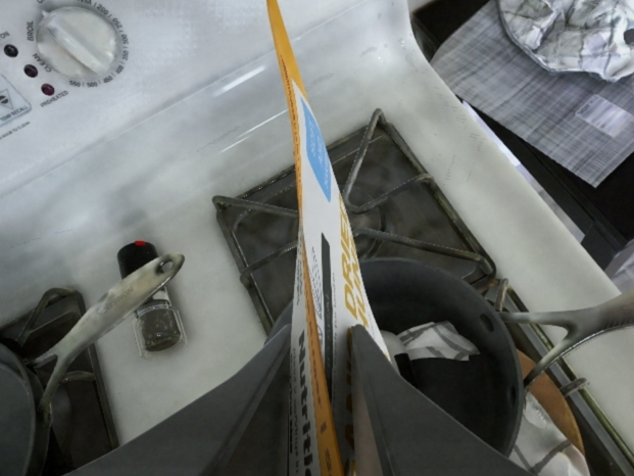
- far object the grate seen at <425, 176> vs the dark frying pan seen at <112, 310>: grate
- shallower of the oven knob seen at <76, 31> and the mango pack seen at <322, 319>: mango pack
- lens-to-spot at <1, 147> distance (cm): 43.2
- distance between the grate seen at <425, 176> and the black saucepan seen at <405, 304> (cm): 13.9
